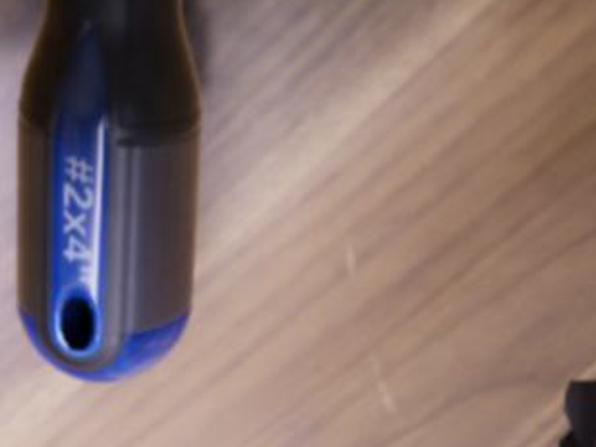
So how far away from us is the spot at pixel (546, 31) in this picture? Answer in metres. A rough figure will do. 0.21 m
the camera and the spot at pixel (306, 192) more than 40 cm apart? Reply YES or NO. NO
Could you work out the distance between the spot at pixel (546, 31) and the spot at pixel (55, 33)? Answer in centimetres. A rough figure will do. 10 cm
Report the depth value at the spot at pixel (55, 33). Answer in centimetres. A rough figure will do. 18 cm
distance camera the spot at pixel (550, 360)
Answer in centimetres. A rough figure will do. 25 cm
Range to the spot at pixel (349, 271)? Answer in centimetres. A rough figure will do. 23 cm
